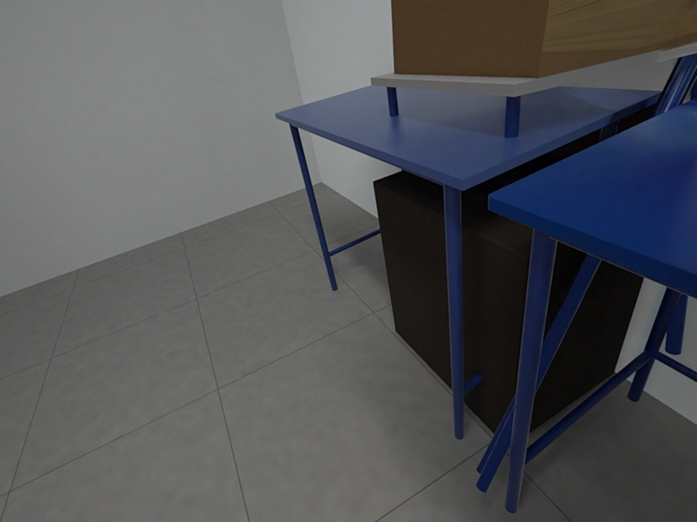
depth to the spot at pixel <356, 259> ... 68 inches
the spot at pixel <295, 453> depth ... 39 inches
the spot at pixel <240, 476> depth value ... 38 inches
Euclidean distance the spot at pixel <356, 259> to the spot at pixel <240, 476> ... 39 inches
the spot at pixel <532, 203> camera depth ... 16 inches
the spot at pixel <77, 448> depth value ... 44 inches
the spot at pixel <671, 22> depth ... 21 inches
